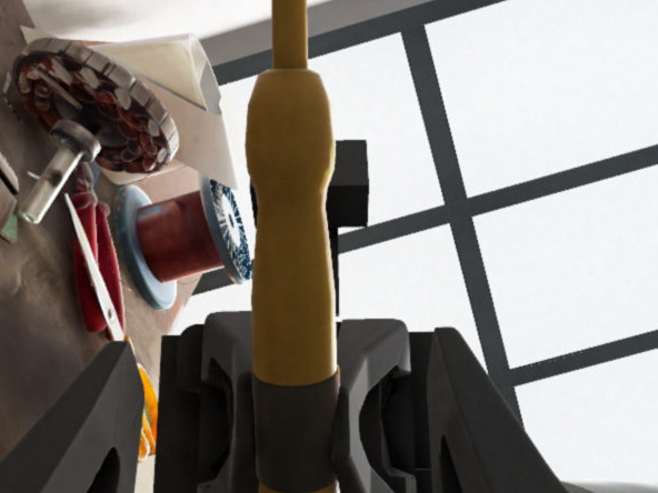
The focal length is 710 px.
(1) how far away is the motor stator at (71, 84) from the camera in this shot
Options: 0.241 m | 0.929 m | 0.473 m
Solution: 0.473 m
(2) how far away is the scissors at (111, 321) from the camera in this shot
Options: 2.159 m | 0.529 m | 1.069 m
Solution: 0.529 m
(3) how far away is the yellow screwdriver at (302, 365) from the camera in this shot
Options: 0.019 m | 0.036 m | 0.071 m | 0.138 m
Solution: 0.138 m
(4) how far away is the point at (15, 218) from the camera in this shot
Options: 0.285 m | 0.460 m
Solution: 0.460 m
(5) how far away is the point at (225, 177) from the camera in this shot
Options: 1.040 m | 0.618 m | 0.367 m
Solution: 0.618 m
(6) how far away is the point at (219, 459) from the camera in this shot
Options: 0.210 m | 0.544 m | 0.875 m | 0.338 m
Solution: 0.210 m
